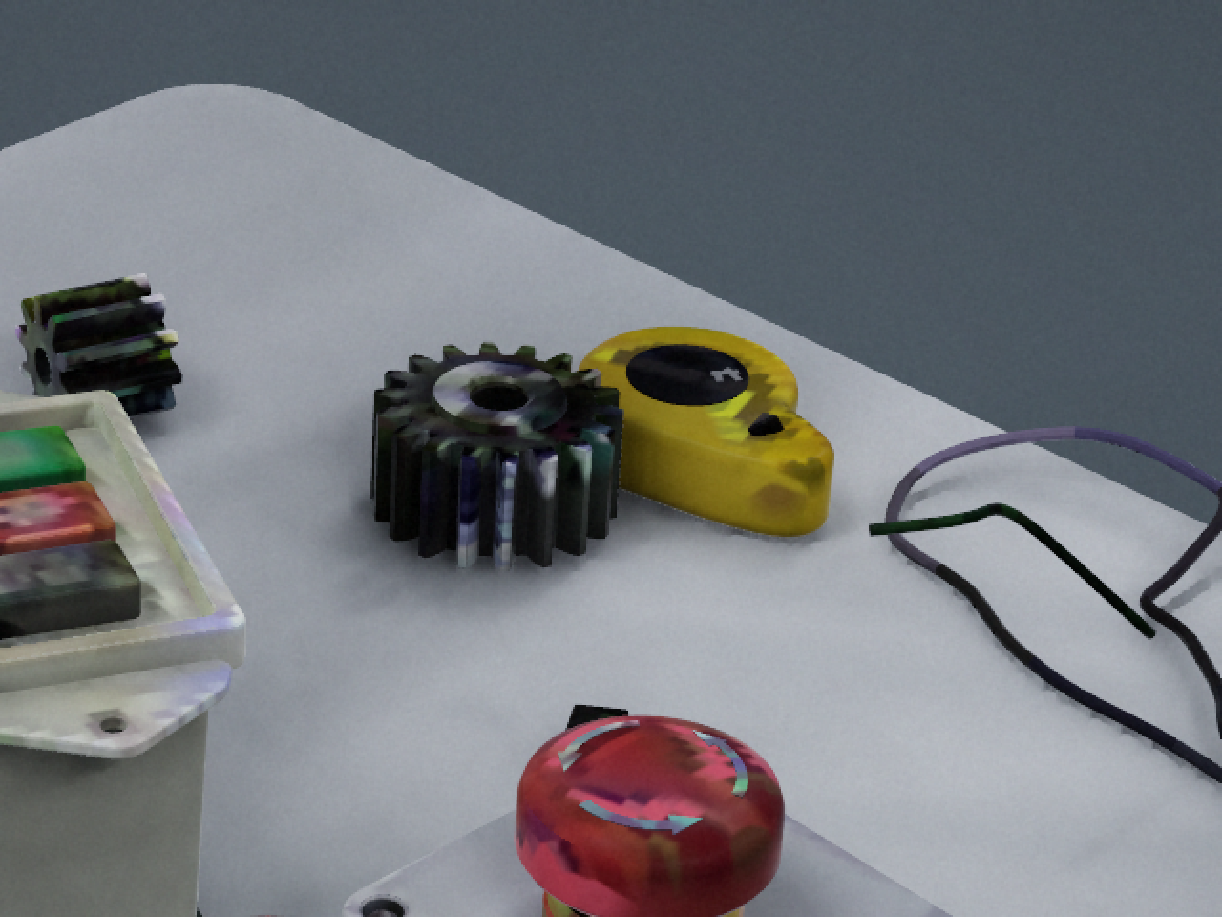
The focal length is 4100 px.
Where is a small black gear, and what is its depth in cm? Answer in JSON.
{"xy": [63, 356], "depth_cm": 83.8}
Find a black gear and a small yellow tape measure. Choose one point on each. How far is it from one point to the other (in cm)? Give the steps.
Black gear: at (554, 472), depth ≈ 80.7 cm
Small yellow tape measure: at (707, 440), depth ≈ 83.0 cm
Difference in the image plane ≈ 3.1 cm
Depth difference = 83.0 - 80.7 = 2.3 cm
Total distance = √(difference in the image plane² + depth difference²) = √(3.1² + 2.3²) = 3.9 cm
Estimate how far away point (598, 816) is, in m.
0.589
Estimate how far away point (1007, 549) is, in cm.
83.6
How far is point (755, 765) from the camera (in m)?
0.604
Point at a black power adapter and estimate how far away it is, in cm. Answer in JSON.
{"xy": [1135, 618], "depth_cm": 72.3}
